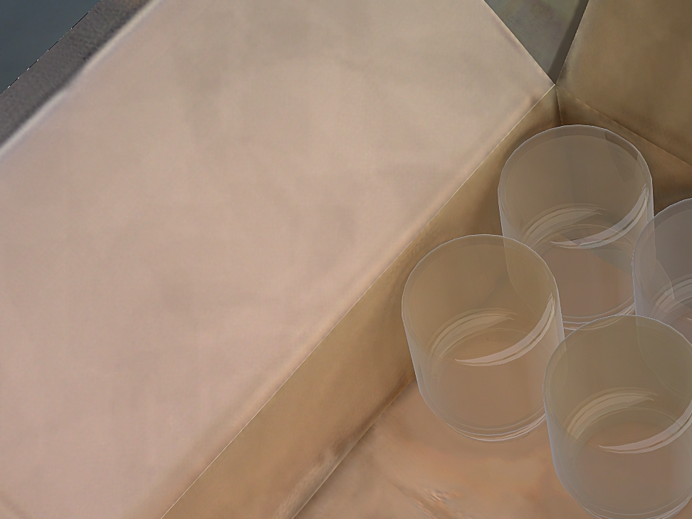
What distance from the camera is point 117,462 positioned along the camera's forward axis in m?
0.90

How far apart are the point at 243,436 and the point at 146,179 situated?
0.330 feet

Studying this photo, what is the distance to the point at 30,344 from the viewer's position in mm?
892

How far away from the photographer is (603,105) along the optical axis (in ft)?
3.21

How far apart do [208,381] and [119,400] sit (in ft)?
0.11

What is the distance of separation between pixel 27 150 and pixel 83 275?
4.9 cm

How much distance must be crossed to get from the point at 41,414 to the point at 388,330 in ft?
0.50

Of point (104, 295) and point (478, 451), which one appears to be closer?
point (104, 295)

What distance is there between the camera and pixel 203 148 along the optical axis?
92.7 cm

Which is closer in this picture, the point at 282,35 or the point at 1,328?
the point at 1,328

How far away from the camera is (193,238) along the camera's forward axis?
36.25 inches

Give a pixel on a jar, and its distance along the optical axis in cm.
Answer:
(468, 291), 95.0 cm

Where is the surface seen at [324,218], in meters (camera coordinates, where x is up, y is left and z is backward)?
(0.015, 0.008, -0.942)

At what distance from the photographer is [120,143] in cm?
91.5

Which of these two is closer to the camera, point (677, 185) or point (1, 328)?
point (1, 328)

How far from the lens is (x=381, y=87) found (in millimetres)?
960

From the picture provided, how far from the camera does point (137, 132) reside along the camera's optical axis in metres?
0.92

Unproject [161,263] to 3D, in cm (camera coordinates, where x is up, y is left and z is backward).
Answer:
(-0.1, 6.7, -91.5)
